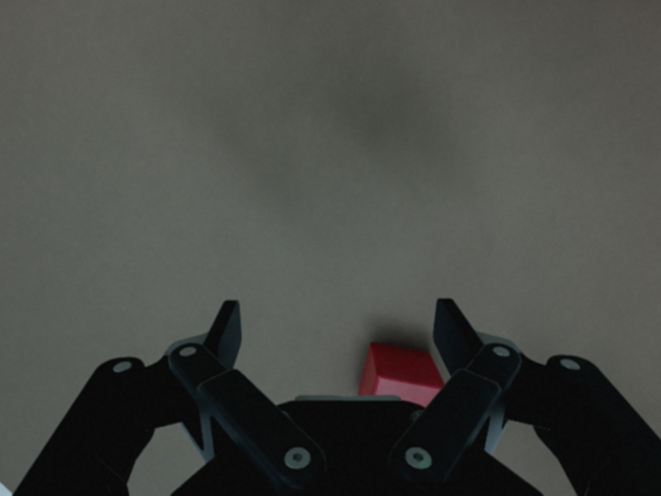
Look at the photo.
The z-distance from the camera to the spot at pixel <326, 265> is two hundred ninety-seven millimetres.
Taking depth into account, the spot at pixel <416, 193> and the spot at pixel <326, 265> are eighty-five millimetres apart.
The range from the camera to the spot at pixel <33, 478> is eighty millimetres.
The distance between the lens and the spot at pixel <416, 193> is two hundred eighty-three millimetres.
